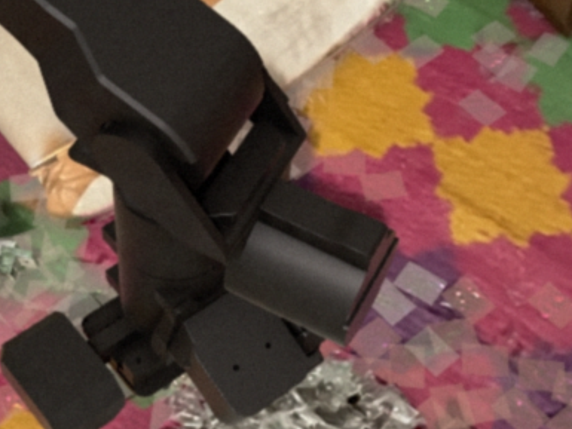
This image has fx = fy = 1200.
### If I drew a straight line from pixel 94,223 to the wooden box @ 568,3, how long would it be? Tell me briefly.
Roughly 373 mm in a straight line.

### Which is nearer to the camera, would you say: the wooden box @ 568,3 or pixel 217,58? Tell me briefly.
Pixel 217,58, by the look of it.

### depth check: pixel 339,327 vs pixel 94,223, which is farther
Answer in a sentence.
My answer is pixel 94,223.

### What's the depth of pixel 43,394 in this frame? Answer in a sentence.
It's roughly 588 mm from the lens.

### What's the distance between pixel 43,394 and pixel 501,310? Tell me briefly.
Around 300 mm.

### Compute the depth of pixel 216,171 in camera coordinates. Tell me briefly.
Roughly 541 mm.

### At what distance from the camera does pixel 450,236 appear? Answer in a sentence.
Its depth is about 779 mm.

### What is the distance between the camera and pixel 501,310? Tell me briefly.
Roughly 748 mm.

